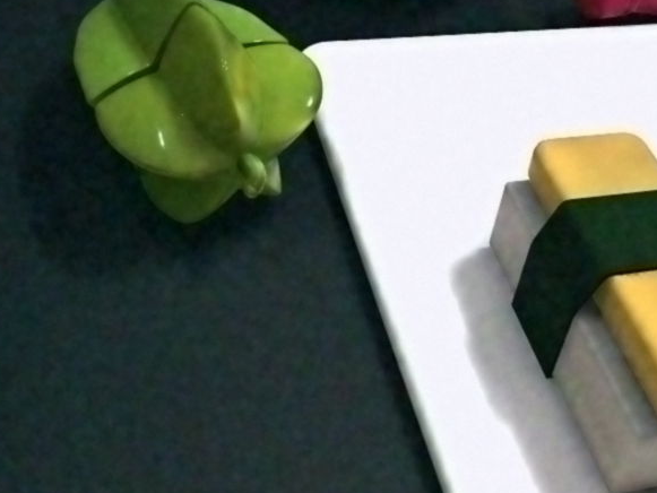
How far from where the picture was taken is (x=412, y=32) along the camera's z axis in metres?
0.33

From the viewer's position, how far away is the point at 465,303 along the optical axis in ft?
0.80

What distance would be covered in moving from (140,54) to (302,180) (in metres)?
0.05

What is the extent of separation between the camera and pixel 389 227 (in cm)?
25.8

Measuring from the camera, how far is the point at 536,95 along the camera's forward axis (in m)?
0.30

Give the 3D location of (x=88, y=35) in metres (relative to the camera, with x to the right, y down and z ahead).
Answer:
(-0.058, -0.052, 0.268)

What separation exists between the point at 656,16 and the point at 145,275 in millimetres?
196

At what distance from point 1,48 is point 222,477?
0.484ft

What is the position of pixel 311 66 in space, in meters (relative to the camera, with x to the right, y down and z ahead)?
(-0.004, -0.042, 0.256)

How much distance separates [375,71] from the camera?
30.0 cm

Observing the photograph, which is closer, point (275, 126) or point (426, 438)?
point (426, 438)

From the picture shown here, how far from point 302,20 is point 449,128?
66 mm

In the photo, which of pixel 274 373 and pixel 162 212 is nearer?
pixel 274 373

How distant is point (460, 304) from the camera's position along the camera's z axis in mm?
243

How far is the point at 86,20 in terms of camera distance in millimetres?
276

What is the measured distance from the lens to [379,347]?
24.1 centimetres
